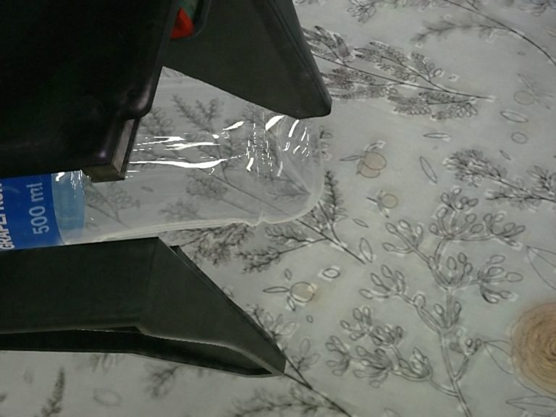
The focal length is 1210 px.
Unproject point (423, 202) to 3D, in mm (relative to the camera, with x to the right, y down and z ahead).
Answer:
(58, -2, 476)

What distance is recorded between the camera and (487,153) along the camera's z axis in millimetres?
491

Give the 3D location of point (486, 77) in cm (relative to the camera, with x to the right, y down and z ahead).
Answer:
(8.9, -5.6, 51.6)

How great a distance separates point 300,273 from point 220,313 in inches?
6.26

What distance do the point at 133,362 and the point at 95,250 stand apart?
16.1 cm

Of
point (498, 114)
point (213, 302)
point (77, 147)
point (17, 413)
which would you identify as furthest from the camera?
point (498, 114)

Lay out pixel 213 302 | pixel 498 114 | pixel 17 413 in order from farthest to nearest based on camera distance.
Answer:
pixel 498 114 → pixel 17 413 → pixel 213 302

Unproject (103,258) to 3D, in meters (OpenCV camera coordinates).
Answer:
(-0.040, 0.011, 0.277)

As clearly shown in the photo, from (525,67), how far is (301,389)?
0.184 metres

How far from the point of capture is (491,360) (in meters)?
0.434

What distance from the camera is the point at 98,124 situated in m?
0.273

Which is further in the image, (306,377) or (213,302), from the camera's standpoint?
(306,377)

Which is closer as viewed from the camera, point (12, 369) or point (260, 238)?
point (12, 369)

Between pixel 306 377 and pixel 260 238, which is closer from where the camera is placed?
pixel 306 377

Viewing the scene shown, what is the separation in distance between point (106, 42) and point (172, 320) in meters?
0.066

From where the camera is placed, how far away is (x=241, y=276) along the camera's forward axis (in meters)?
0.455

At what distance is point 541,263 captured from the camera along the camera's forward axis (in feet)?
1.507

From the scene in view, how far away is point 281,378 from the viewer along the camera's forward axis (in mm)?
429

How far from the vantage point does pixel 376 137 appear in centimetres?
49.6

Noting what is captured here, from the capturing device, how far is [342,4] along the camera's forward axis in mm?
542

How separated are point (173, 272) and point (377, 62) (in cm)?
26.3

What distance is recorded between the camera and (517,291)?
45.2 centimetres

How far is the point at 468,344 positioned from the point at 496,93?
12.5cm
